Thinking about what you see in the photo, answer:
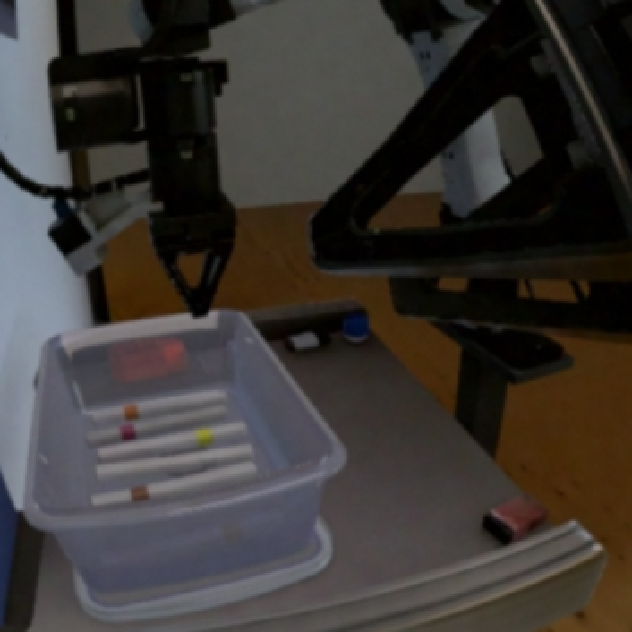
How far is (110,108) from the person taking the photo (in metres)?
0.36

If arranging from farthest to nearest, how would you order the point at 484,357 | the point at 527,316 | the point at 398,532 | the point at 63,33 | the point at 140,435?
the point at 63,33, the point at 484,357, the point at 140,435, the point at 398,532, the point at 527,316

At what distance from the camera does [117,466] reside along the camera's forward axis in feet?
1.35

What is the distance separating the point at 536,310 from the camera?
0.496 feet

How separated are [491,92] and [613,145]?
4.0 cm

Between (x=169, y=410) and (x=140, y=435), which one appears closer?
(x=140, y=435)

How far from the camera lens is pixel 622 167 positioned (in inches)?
3.30

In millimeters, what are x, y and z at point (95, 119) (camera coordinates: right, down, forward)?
(-152, -136, 361)

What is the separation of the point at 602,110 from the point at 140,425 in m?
0.45

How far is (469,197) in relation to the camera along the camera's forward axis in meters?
0.55

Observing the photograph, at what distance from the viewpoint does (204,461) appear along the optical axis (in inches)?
16.85

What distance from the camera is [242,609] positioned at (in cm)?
32.3

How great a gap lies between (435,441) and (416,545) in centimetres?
12.9

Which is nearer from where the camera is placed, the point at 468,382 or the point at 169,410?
the point at 169,410

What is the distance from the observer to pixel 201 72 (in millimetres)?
384

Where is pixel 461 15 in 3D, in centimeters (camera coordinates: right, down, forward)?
(13.3, -26.1, 44.7)

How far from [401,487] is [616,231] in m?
0.36
